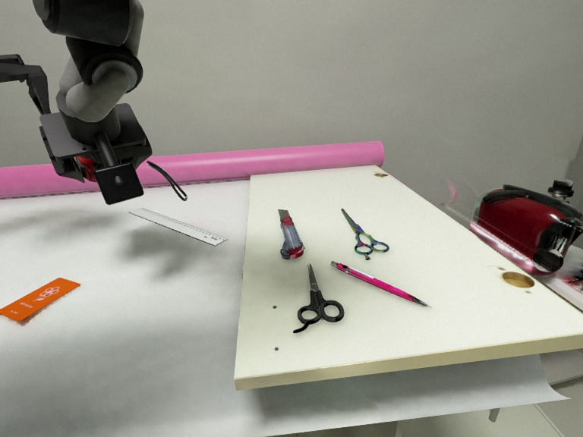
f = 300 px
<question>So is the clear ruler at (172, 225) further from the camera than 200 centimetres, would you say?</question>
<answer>no</answer>
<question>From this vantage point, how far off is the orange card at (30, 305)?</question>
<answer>42.9 centimetres</answer>
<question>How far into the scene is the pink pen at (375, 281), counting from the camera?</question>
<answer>40.0 centimetres</answer>
